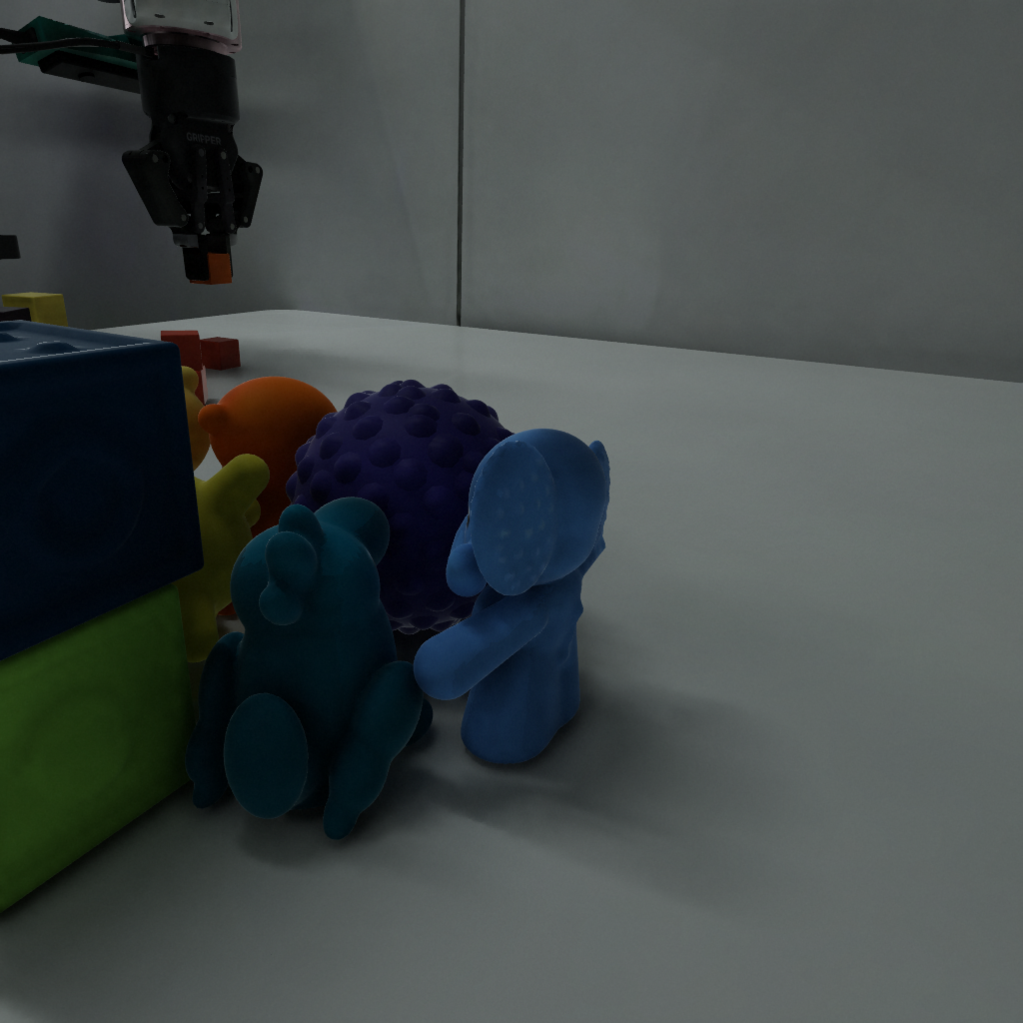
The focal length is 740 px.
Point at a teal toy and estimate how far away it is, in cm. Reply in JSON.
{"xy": [289, 747], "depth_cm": 15.9}
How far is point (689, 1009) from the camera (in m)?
0.136
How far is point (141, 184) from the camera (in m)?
0.586
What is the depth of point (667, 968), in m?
0.144
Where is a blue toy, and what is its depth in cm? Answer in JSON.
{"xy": [526, 491], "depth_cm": 16.1}
